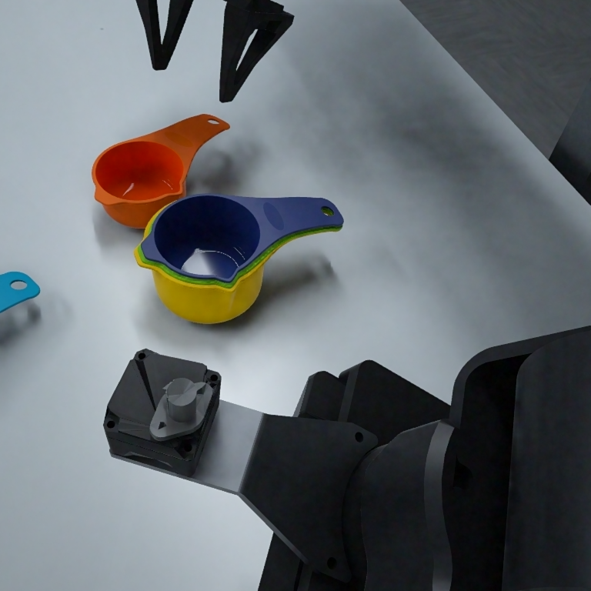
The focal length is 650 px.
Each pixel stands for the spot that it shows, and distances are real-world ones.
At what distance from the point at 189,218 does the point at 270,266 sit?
0.073 m

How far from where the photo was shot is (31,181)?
53.0 cm

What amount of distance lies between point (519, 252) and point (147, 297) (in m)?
0.297

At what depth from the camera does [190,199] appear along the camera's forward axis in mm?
453

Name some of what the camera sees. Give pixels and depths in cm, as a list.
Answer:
- light blue measuring cup (6, 302): 42.5 cm
- yellow measuring cup (215, 305): 43.3 cm
- dark blue measuring cup (201, 243): 48.2 cm
- green measuring cup (252, 265): 42.4 cm
- orange measuring cup (150, 177): 53.7 cm

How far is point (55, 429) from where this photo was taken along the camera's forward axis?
15.97 inches

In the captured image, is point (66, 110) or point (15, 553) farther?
point (66, 110)

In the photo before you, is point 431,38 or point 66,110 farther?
point 431,38

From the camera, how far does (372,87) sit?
64.3cm

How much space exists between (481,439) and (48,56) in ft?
1.991

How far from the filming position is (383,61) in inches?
26.40

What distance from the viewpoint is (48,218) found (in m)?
0.508

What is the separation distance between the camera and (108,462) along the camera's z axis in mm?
395

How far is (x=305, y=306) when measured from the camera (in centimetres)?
47.7

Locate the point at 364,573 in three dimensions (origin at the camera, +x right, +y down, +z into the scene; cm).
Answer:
(2.0, 8.0, 18.7)

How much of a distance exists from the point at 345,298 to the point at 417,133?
21.1 cm

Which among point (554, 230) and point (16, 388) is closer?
point (16, 388)

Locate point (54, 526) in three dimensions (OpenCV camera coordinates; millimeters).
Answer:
(-138, 132, 371)
